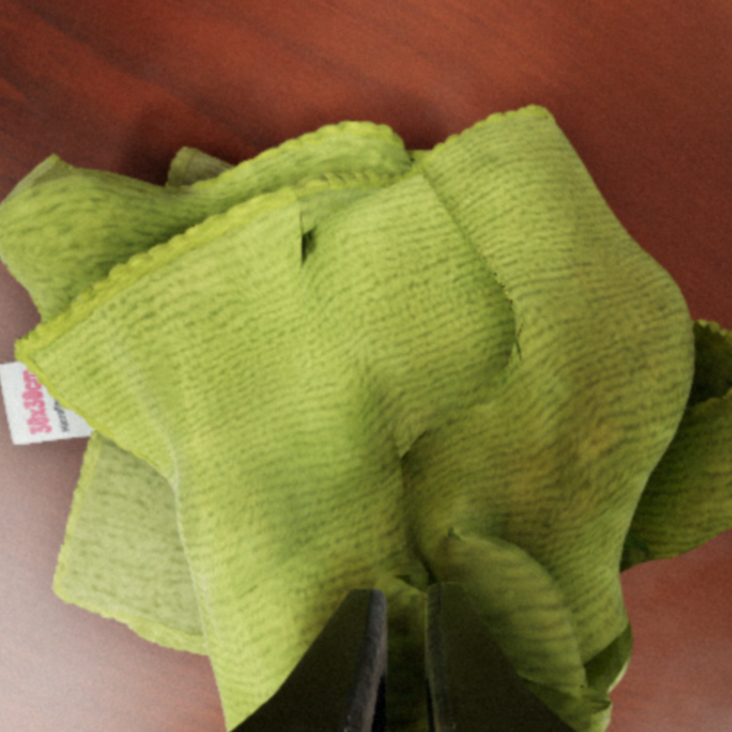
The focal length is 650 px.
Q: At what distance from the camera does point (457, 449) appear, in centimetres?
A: Estimated at 11.4 centimetres.
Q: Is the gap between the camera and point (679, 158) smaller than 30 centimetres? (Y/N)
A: Y.
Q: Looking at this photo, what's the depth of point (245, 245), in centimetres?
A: Around 12.1 centimetres.
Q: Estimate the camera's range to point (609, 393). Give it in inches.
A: Maybe 3.7 inches.
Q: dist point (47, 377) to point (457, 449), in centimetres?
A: About 8.9 centimetres, straight-line.
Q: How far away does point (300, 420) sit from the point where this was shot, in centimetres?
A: It's roughly 12.7 centimetres from the lens.
